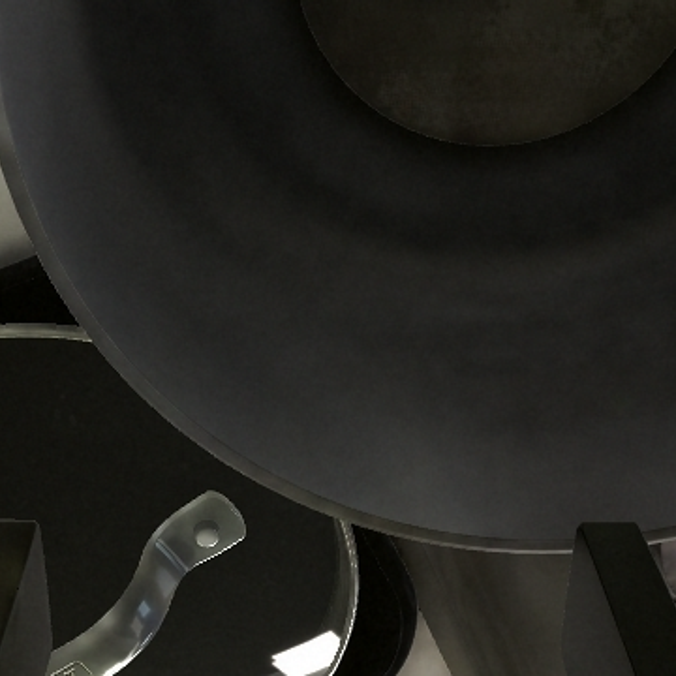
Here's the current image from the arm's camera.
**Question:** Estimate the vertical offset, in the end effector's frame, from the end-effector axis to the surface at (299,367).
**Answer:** down 12 mm

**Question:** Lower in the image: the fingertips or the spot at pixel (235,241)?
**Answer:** the fingertips

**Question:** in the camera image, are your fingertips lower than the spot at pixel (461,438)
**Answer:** yes

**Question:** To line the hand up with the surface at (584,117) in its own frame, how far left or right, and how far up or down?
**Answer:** right 59 mm and up 23 mm

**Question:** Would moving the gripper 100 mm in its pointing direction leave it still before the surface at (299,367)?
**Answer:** no

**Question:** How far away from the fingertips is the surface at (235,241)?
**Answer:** approximately 103 mm

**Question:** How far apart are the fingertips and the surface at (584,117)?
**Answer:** approximately 127 mm

